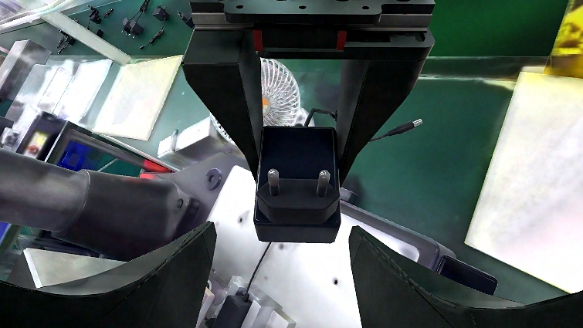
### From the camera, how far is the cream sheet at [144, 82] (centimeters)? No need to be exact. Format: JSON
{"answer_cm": 115}

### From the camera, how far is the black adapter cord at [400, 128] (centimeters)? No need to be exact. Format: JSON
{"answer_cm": 32}

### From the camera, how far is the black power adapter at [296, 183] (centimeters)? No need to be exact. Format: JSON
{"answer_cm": 13}

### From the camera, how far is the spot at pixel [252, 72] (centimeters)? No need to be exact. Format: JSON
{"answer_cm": 15}

